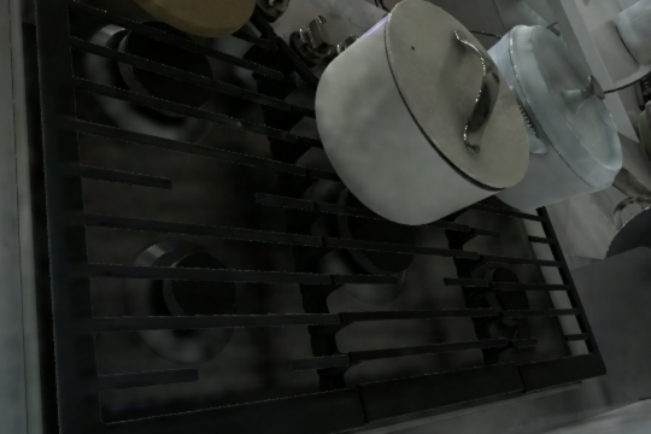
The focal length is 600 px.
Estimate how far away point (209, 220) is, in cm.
53.9
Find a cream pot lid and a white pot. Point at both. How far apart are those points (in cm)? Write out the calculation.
Cream pot lid: at (417, 47), depth ≈ 53.4 cm
White pot: at (383, 153), depth ≈ 52.1 cm
Difference across the image ≈ 10.2 cm
Depth difference = 53.4 - 52.1 = 1.3 cm
Straight-line distance = sqrt(difference across the image^2 + depth difference^2) = sqrt(10.2^2 + 1.3^2) = 10.3 cm
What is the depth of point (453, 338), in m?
0.72
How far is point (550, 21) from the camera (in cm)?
193.9
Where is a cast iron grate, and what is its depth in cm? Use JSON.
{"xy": [374, 405], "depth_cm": 49.1}
